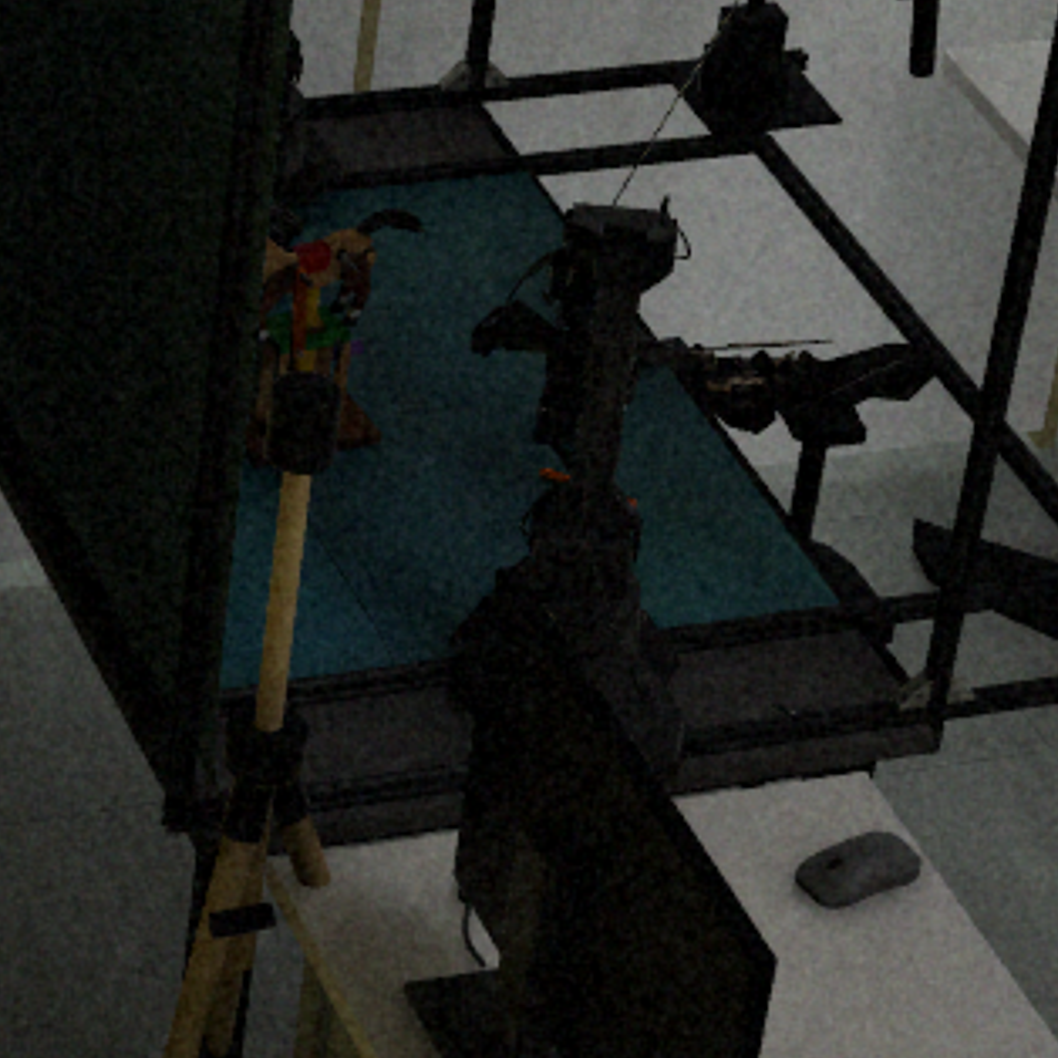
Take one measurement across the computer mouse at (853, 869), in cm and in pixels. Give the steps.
True size ≈ 11.1 cm
Edge pixels: (802, 888), (912, 849)
Size in pixels = √((912 − 802)² + (888 − 849)²) = 117 px
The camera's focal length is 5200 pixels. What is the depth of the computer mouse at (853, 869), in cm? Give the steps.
Depth = focal length × true size / size in pixels = 5200 × 11.1 / 117 = 493.3 cm
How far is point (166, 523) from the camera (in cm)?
471.9
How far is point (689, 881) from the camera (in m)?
4.099
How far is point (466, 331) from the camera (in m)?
5.444
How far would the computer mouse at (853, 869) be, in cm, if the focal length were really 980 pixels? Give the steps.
Depth = focal length × true size / size in pixels = 980 × 11.1 / 117 = 93.0 cm
